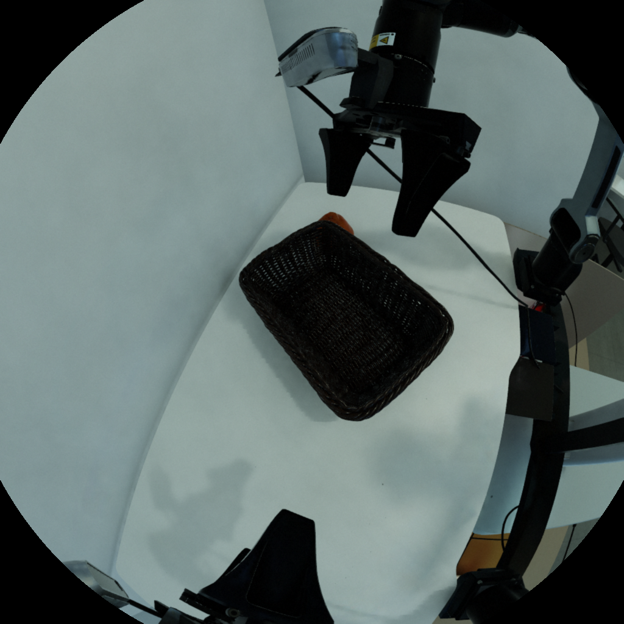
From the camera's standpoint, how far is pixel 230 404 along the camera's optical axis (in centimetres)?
37.8

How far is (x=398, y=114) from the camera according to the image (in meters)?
0.118

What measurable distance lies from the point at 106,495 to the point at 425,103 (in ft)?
2.294

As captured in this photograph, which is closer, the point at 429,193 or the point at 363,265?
the point at 429,193

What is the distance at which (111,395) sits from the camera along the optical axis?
28.0 cm

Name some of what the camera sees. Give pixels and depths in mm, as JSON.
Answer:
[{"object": "dark brown woven basket", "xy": [294, 336], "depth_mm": 345}]

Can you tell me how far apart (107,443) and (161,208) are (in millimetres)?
404

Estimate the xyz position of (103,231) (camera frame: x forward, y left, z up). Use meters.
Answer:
(0.227, 0.275, 0.106)

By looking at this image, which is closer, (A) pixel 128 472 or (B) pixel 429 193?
(B) pixel 429 193

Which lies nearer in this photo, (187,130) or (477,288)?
(187,130)

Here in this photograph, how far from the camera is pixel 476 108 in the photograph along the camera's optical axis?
327 mm

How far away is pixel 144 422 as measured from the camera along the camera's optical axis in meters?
0.350

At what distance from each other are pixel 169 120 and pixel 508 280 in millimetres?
697

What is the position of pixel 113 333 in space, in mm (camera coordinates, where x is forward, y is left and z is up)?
(277, 294, -31)

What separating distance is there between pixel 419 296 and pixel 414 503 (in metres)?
0.303

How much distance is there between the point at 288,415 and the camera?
0.356m

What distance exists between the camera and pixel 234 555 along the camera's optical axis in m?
0.239

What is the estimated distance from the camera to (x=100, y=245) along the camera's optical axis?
22.9cm
